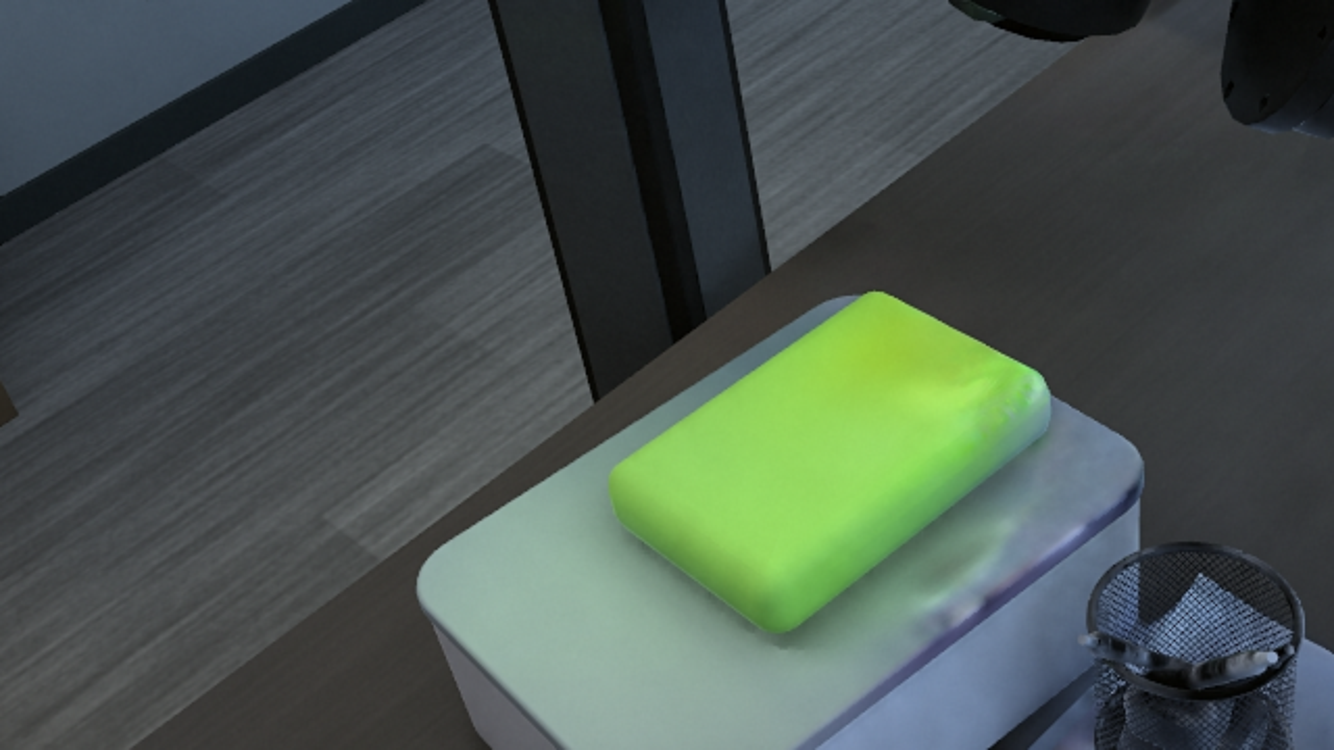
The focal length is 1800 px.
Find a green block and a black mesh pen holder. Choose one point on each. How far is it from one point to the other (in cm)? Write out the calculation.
Green block: pixel (847, 392), depth ≈ 86.8 cm
Black mesh pen holder: pixel (1155, 703), depth ≈ 79.2 cm
Difference across the image ≈ 18.6 cm
Depth difference = 86.8 - 79.2 = 7.6 cm
Distance = √(difference across the image² + depth difference²) = √(18.6² + 7.6²) = 20.1 cm
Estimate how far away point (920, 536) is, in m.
0.841
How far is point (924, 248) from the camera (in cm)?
118.8
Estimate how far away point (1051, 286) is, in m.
1.135
